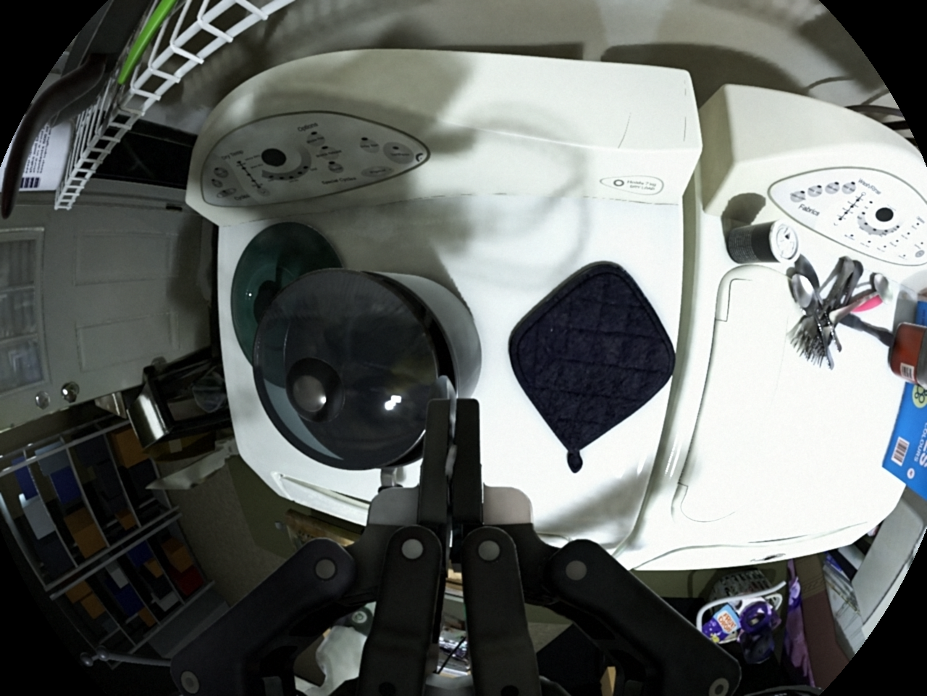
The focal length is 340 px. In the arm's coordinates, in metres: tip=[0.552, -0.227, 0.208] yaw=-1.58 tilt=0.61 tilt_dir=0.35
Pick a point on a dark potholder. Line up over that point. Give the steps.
Dark potholder: pixel (589, 364)
Where the gripper would land: (521, 323)
Offset right in the picture ≈ 0.074 m
Offset up in the picture ≈ -0.040 m
Picture right, in the arm's axes = (cos(yaw), sin(yaw)) = (cos(-1.58), sin(-1.58)) = (-0.009, -1.000)
Picture up, in the arm's axes = (-sin(yaw), cos(yaw)) = (1.000, -0.009)
Move = offset right × picture right + offset up × picture up = 0.074 × (-0.009, -1.000) + (-0.040) × (1.000, -0.009) = (-0.041, -0.074) m
Goal = tip + move = (0.552, -0.227) + (-0.041, -0.074) = (0.511, -0.301) m
Length of the move = √((-0.041)² + (-0.074)²) = 0.085 m
Lined up before the move (within 0.02 m)? 0.085 ≥ 0.02, so no
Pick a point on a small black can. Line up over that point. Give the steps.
Small black can: pixel (776, 245)
Where the gripper would land: (521, 323)
Offset right in the picture ≈ 0.250 m
Offset up in the picture ≈ 0.093 m
Picture right, in the arm's axes = (cos(yaw), sin(yaw)) = (cos(-1.58), sin(-1.58)) = (-0.009, -1.000)
Picture up, in the arm's axes = (-sin(yaw), cos(yaw)) = (1.000, -0.009)
Move = offset right × picture right + offset up × picture up = 0.250 × (-0.009, -1.000) + 0.093 × (1.000, -0.009) = (0.091, -0.251) m
Goal = tip + move = (0.552, -0.227) + (0.091, -0.251) = (0.643, -0.478) m
Length of the move = √(0.091² + (-0.251)²) = 0.267 m
Lined up before the move (within 0.02 m)? 0.267 ≥ 0.02, so no
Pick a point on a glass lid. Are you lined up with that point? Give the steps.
Glass lid: pixel (363, 402)
Where the gripper would land: (521, 323)
Offset right in the picture ≈ -0.117 m
Offset up in the picture ≈ -0.053 m
Picture right, in the arm's axes = (cos(yaw), sin(yaw)) = (cos(-1.58), sin(-1.58)) = (-0.009, -1.000)
Picture up, in the arm's axes = (-sin(yaw), cos(yaw)) = (1.000, -0.009)
Move = offset right × picture right + offset up × picture up = -0.117 × (-0.009, -1.000) + (-0.053) × (1.000, -0.009) = (-0.052, 0.117) m
Goal = tip + move = (0.552, -0.227) + (-0.052, 0.117) = (0.500, -0.110) m
Length of the move = √((-0.052)² + 0.117²) = 0.128 m
Lined up (within 0.02 m)? 0.128 ≥ 0.02, so no
